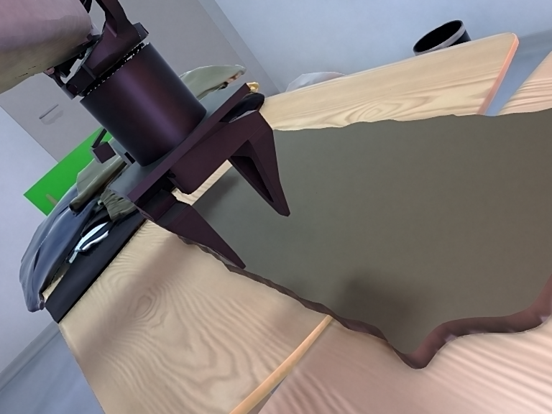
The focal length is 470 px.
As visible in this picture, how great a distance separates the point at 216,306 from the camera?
48.7 cm

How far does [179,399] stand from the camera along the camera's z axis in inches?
16.07

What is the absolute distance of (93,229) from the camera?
93.5cm

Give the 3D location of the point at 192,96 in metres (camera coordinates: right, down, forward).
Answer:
(-0.053, -0.070, 0.297)

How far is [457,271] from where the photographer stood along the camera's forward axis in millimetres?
304

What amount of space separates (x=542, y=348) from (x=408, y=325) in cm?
7.6

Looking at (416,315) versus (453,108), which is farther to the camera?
(453,108)

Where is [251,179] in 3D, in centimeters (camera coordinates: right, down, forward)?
(-1.9, -2.1, 35.5)

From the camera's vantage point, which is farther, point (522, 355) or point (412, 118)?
point (412, 118)

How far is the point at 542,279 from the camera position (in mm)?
259

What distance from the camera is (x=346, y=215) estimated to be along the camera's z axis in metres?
0.443

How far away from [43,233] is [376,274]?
3.230ft

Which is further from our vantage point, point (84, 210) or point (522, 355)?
point (84, 210)

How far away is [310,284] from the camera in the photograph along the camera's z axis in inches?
15.58

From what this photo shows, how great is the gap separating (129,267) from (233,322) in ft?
1.146

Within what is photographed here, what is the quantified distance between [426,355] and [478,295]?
0.047 meters

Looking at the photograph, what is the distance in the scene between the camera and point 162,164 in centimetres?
27.6
